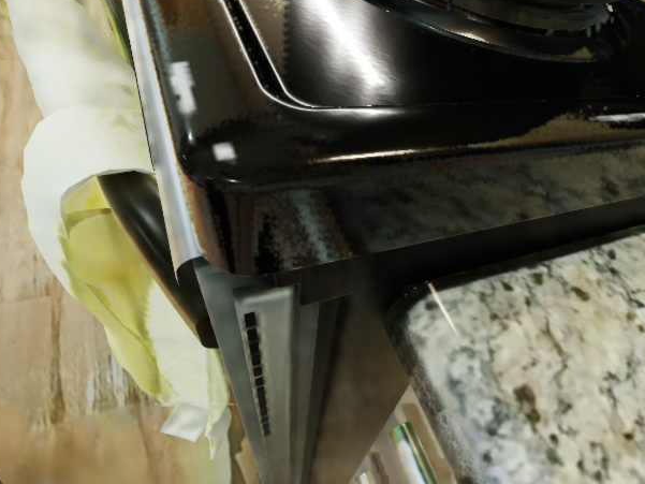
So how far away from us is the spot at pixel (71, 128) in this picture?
18.6 centimetres
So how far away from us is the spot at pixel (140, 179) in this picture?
18.4 centimetres
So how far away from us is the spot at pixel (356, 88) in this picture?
11.8 centimetres
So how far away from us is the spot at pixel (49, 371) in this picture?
99.4 centimetres
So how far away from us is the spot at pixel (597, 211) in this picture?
15.2 centimetres
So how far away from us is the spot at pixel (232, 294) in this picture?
12.8 centimetres
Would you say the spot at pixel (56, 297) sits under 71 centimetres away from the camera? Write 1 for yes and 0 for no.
0
